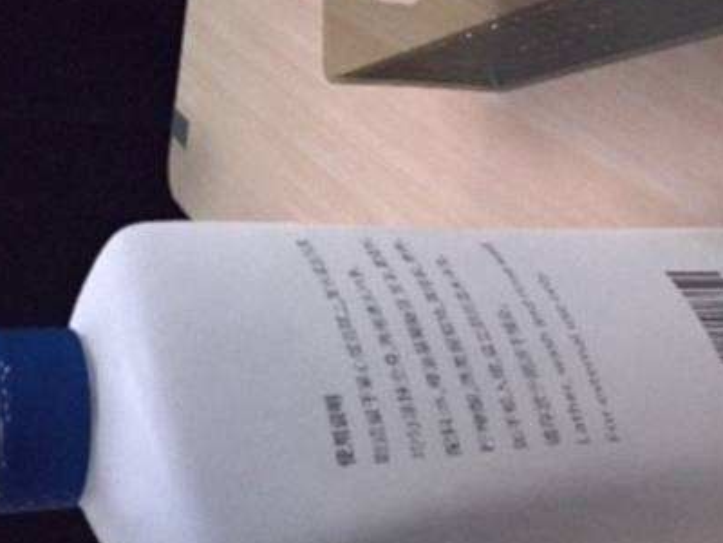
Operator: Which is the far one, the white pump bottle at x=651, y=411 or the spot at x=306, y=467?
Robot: the white pump bottle at x=651, y=411
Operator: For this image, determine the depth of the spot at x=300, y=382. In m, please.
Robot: 0.244 m
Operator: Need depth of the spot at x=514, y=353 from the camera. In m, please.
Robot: 0.267 m
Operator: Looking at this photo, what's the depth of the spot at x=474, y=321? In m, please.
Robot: 0.271 m
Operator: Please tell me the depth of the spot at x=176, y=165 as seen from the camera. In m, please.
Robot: 0.906 m
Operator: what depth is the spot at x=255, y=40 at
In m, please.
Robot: 0.752 m
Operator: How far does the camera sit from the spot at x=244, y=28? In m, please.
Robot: 0.770 m
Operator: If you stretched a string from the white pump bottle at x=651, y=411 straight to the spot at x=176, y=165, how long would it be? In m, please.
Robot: 0.676 m
